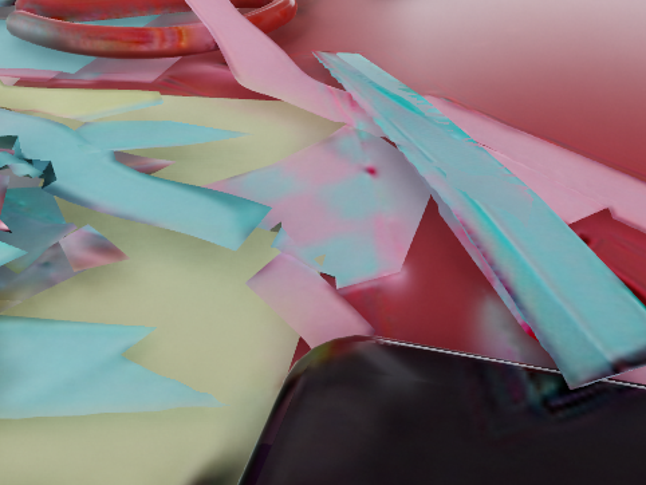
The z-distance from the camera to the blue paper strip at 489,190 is 4.6 in.
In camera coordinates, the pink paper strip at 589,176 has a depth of 5.2 in.
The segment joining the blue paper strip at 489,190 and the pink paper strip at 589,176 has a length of 1.2 in.
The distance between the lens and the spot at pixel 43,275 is 4.5 in.
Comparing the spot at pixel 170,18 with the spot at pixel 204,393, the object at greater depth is the spot at pixel 170,18.
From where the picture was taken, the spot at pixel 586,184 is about 5.1 in away.
